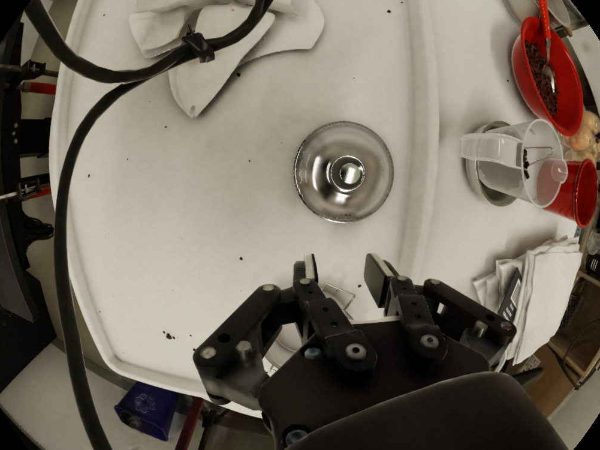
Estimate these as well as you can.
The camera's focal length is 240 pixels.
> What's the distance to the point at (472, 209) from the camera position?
approximately 235 mm
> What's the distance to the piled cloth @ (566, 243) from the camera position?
approximately 194 mm
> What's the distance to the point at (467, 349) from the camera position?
approximately 68 mm
